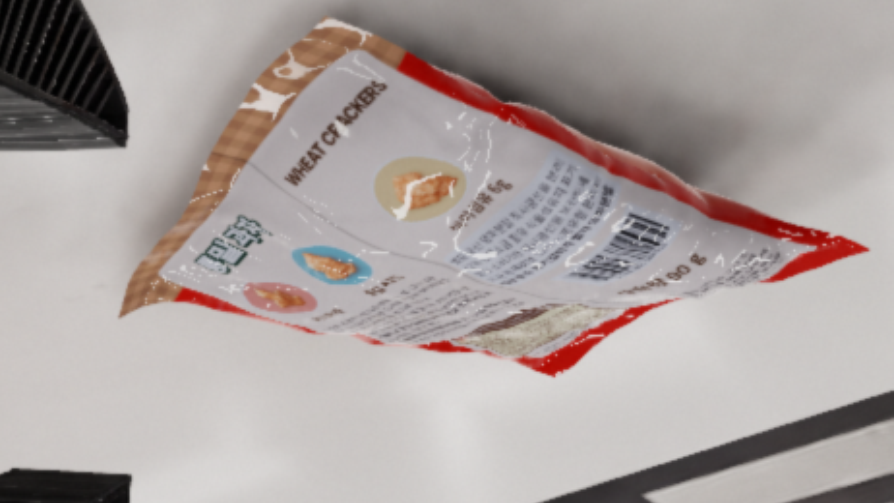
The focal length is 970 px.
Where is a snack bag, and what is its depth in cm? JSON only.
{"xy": [451, 184], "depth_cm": 27.1}
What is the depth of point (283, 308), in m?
0.351
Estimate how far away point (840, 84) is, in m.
0.330
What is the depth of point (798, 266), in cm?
35.0
